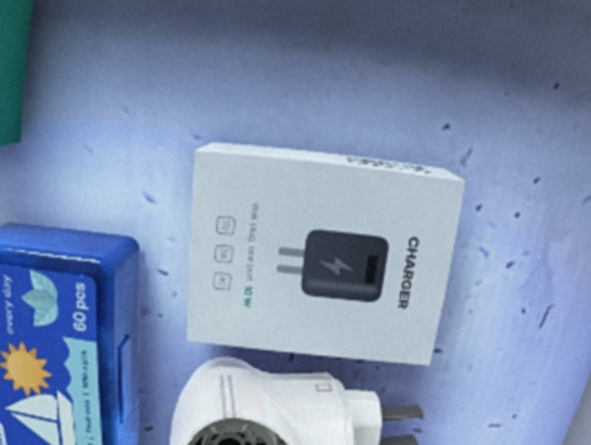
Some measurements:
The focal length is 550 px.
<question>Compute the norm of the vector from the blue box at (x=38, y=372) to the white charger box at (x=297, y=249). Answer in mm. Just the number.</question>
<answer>89</answer>
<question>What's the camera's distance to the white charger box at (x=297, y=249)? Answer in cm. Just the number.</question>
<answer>14.8</answer>
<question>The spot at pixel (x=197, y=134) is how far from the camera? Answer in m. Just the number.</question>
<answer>0.166</answer>
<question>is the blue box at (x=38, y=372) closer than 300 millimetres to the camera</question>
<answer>yes</answer>
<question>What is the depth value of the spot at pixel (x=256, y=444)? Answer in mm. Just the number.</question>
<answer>159</answer>
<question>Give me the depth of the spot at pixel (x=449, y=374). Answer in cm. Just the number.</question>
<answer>18.1</answer>
